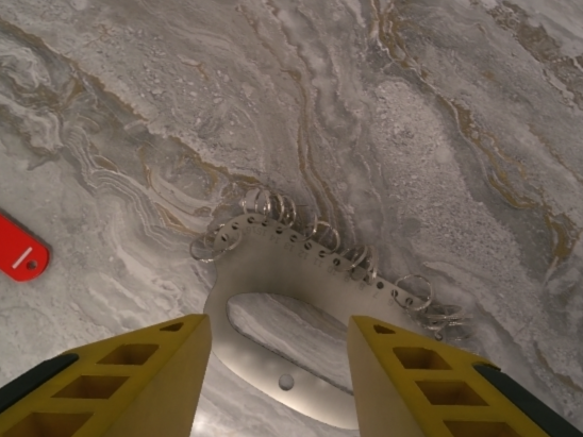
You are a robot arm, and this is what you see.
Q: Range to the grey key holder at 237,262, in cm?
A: 16.6
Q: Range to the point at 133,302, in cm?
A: 16.1
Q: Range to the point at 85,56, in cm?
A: 18.2
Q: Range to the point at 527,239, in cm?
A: 18.9
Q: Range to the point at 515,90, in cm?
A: 20.8
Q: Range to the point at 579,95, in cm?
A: 21.2
